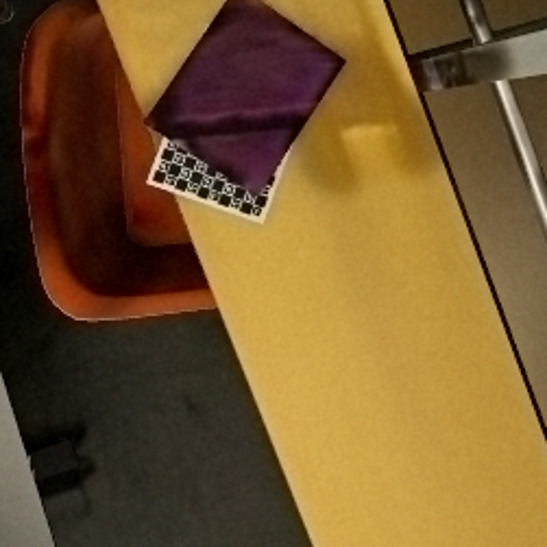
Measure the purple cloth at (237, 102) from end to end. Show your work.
Real size ~ 28.2 cm
Endpoints: (200, 159), (291, 23)
Size in the image = sqrt((291 - 200)**2 + (159 - 23)**2) = 164 px
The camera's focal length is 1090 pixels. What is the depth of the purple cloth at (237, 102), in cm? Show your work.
Distance = focal length * real size / size in the image = 1090 * 28.2 / 164 = 187.4 cm
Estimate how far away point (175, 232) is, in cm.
214.8
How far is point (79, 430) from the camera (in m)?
2.526
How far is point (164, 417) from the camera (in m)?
2.578
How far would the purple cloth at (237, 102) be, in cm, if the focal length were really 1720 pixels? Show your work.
Distance = focal length * real size / size in the image = 1720 * 28.2 / 164 = 295.8 cm
